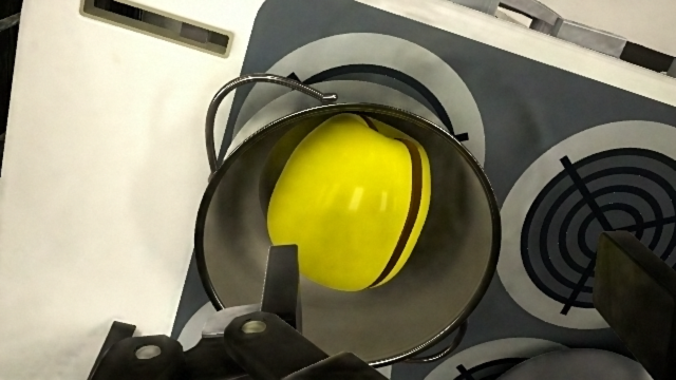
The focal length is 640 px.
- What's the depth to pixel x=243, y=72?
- 0.275 metres
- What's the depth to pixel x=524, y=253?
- 0.321 metres
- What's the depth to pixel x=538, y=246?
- 0.319 metres
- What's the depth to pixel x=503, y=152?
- 0.297 metres
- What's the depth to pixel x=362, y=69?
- 0.277 metres
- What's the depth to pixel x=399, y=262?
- 0.254 metres
